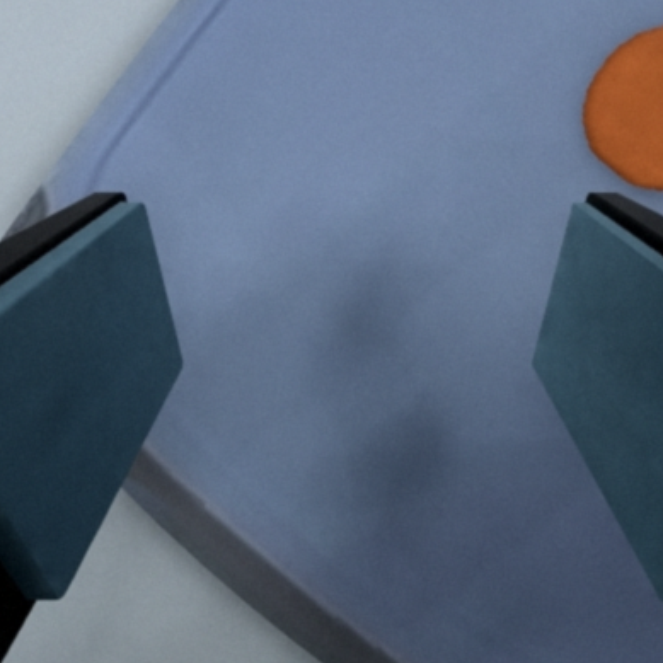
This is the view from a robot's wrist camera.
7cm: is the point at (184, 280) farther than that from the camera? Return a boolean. true
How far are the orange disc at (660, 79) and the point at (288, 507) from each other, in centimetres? about 15.1cm
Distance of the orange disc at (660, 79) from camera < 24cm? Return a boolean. true
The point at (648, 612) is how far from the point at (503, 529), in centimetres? about 4.6cm
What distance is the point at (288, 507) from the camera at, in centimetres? about 12.7cm
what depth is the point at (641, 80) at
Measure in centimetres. about 11.2cm
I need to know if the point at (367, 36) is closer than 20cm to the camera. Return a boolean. true
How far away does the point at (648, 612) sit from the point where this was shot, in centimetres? about 12.4cm
